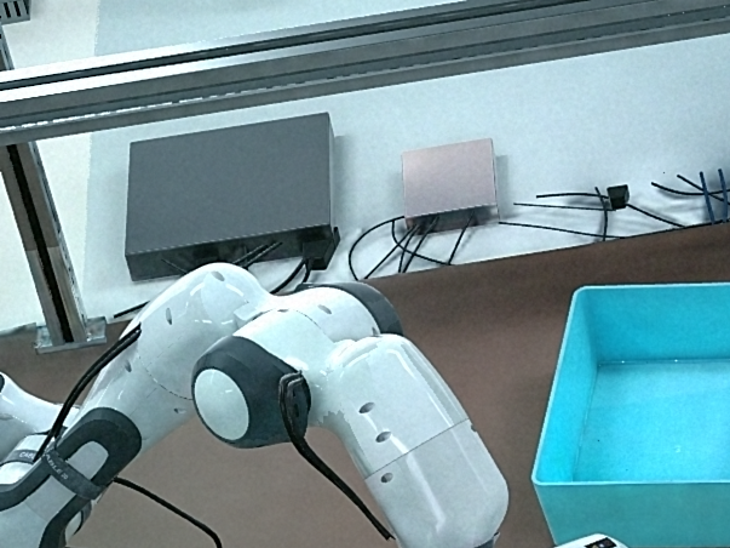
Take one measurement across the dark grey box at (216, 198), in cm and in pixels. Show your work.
Physical span ≈ 24.5 cm
Opposite edges: (127, 212), (335, 180)
Span in the image = sqrt((335 - 127)^2 + (212 - 180)^2) = 210 px
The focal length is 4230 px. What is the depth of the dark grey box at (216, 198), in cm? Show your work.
Distance = focal length * physical span / span in the image = 4230 * 24.5 / 210 = 493.5 cm
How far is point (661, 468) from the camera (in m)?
4.479
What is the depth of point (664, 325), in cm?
458.4
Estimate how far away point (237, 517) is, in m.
4.527
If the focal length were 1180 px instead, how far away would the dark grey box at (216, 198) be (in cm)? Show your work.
Distance = focal length * physical span / span in the image = 1180 * 24.5 / 210 = 137.7 cm
